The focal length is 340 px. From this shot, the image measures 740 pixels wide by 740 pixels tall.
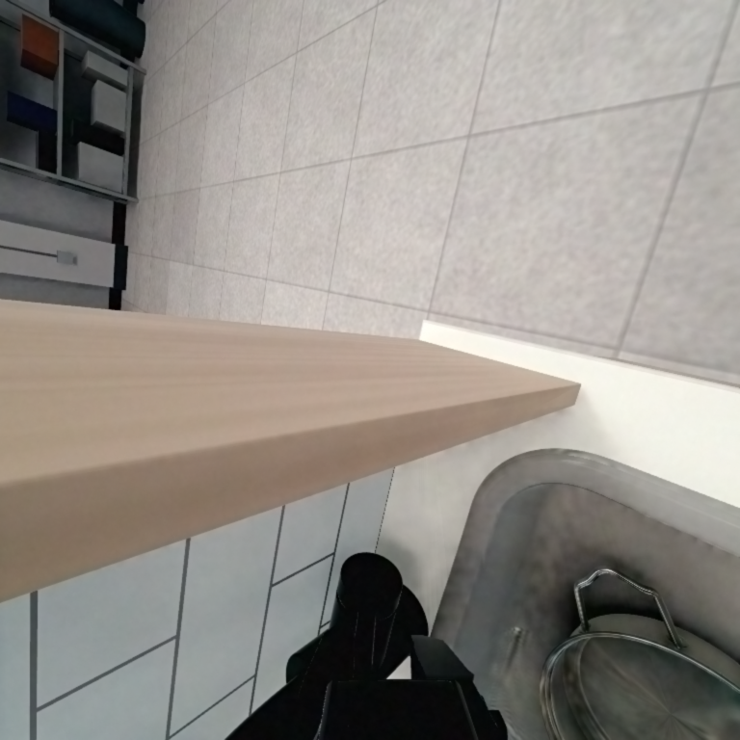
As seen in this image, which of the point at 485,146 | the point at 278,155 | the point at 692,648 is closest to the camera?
the point at 692,648

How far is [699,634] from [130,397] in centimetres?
24.5

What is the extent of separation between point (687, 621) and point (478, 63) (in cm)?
115.2

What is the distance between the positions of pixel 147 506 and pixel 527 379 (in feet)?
0.366

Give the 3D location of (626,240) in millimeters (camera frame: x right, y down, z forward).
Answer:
(501, -253, 668)

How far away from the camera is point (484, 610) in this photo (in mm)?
179

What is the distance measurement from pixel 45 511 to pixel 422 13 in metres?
1.421

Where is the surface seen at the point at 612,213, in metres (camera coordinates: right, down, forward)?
(0.483, -0.312, 0.684)

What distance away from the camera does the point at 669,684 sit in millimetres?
163

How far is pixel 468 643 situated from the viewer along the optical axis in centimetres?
17.9

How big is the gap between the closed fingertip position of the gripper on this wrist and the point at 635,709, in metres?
0.147

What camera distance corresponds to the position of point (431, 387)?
0.071 meters

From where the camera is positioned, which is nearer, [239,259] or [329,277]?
[329,277]

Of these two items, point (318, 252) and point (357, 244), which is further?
point (318, 252)

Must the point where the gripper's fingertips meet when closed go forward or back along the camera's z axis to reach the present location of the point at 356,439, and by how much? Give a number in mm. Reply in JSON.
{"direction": "back", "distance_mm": 86}

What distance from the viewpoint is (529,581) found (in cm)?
20.1

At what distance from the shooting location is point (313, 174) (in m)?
1.332

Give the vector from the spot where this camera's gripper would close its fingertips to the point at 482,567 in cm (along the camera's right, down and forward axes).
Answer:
(4.7, -1.9, 2.8)

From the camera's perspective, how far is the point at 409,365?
0.093 meters

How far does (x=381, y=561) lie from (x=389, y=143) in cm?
121.1

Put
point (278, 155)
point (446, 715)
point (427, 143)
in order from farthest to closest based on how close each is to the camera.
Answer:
1. point (278, 155)
2. point (427, 143)
3. point (446, 715)

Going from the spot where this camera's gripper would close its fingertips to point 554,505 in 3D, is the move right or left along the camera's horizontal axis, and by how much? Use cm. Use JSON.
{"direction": "right", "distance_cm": 9.8}

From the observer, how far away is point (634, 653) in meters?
0.171

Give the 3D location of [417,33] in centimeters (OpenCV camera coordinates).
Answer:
(13.9, -97.9, 99.6)

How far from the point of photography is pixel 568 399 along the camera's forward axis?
123 millimetres

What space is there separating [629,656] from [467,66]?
46.59 inches

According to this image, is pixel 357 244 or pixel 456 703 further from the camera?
pixel 357 244
